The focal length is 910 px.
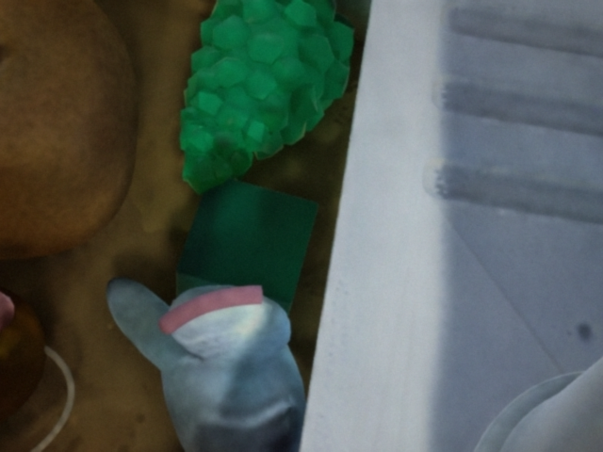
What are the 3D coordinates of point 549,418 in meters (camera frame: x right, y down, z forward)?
(0.031, 0.024, 0.114)

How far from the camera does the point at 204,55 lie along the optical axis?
24.5 centimetres

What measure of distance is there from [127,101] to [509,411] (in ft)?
0.408

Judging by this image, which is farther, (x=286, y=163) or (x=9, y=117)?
(x=286, y=163)

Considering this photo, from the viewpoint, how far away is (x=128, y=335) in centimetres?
21.8

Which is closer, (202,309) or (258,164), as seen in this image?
(202,309)

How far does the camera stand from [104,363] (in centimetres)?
23.6

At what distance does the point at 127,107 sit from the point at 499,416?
0.123 m

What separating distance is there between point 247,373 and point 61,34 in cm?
8.8

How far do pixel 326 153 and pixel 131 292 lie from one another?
3.17 inches

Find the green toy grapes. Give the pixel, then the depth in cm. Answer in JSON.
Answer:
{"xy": [288, 72], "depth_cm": 24.3}

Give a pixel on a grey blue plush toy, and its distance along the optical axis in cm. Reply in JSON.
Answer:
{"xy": [244, 383], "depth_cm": 20.4}

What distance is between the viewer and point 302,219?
0.758 ft

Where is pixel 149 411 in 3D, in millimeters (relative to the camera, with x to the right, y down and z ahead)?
(-39, 47, 232)

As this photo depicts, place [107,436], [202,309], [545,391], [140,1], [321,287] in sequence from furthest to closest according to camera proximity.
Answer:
[140,1] > [321,287] > [107,436] > [202,309] > [545,391]

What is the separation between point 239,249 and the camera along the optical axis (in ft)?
0.739

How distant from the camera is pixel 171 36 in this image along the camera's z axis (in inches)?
11.12

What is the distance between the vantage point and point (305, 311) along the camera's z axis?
251mm

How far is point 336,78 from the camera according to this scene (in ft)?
0.847
